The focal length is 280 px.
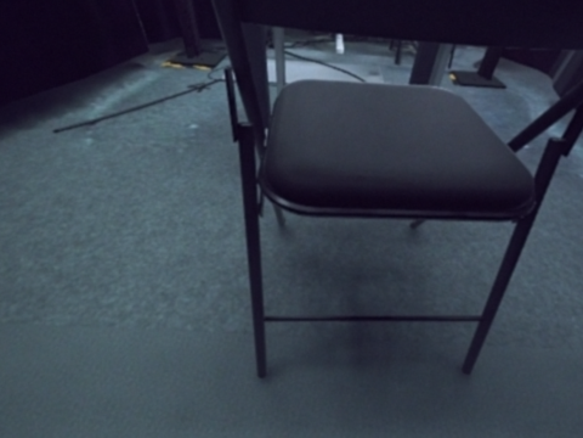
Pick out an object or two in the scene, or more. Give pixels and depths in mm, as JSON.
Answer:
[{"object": "folding chair", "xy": [339, 158], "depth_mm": 360}]

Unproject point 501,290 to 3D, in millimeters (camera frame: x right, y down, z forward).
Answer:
(359, 121, 434)

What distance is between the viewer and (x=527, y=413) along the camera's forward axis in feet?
1.58

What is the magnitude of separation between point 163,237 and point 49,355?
33.0cm

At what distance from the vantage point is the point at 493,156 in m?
0.36

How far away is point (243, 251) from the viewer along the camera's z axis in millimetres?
797

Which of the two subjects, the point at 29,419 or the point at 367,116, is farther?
the point at 29,419

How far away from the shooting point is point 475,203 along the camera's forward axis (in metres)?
0.32

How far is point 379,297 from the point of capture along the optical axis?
26.52 inches

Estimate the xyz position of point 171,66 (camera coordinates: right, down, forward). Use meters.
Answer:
(-0.735, -0.973, 1.922)

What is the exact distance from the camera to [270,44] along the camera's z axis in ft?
7.86

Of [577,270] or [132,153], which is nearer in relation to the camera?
[577,270]

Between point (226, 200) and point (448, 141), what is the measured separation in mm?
717

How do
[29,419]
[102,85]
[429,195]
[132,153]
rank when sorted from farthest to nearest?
1. [102,85]
2. [132,153]
3. [29,419]
4. [429,195]

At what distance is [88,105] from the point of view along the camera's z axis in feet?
4.85

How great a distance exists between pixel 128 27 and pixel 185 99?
0.46m

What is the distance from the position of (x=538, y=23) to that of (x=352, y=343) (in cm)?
58.7

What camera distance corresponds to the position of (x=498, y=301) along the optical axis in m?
0.44
